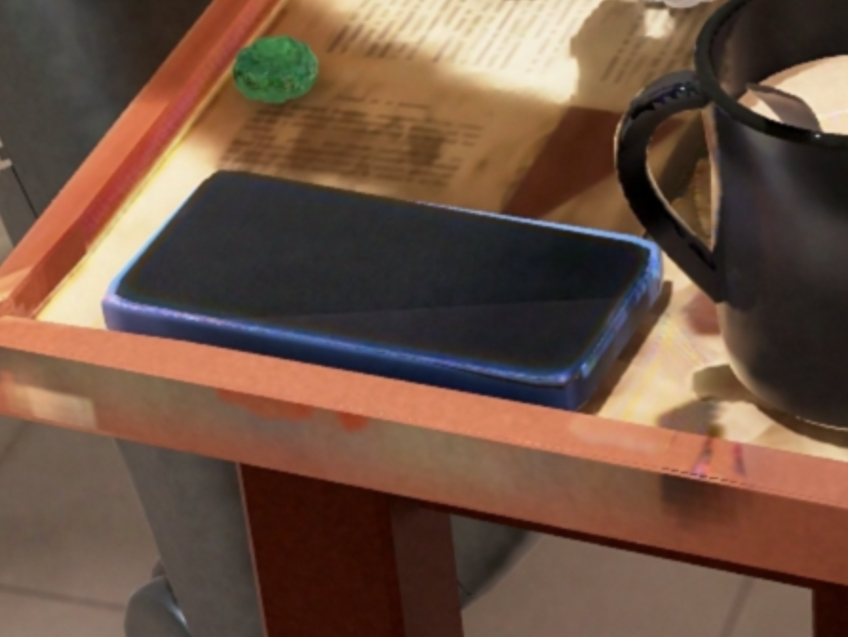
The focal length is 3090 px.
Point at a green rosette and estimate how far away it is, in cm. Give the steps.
Location: (261, 73)
Opposite edges: (232, 69), (317, 69)
Size in the image = 317 - 232 = 85 px
Actual size: about 2.5 cm
Distance = focal length * actual size / size in the image = 3090 * 2.5 / 85 = 90.9 cm
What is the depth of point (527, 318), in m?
0.808
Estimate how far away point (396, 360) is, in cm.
80.3
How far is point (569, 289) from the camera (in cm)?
81.6
